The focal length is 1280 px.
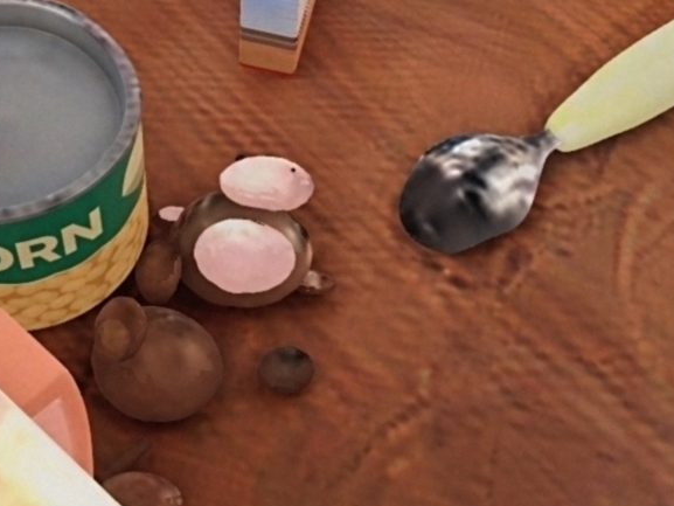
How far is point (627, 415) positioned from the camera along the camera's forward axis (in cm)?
33.0

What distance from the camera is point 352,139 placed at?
36.6 cm

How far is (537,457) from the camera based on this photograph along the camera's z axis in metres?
0.323

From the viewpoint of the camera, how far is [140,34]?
37.9cm

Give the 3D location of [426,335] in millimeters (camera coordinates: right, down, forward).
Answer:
(24, 22, 337)

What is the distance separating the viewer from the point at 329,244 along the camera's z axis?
349mm

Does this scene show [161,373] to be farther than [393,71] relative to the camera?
No

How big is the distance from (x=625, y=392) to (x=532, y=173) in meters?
0.065

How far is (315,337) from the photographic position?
33.4 centimetres

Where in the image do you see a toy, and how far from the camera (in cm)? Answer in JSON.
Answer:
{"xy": [265, 260], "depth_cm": 30.6}

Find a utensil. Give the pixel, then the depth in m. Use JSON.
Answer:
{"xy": [445, 191], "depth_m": 0.346}

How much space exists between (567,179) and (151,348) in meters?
0.133

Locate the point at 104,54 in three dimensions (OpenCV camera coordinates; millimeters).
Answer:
(-56, -48, 309)

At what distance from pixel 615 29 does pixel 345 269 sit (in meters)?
0.122

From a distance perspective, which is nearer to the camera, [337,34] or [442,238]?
[442,238]

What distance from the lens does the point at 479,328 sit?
0.339m

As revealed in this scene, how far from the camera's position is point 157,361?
0.304 metres

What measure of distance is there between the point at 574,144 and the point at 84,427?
0.192 m

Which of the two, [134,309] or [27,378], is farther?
[134,309]
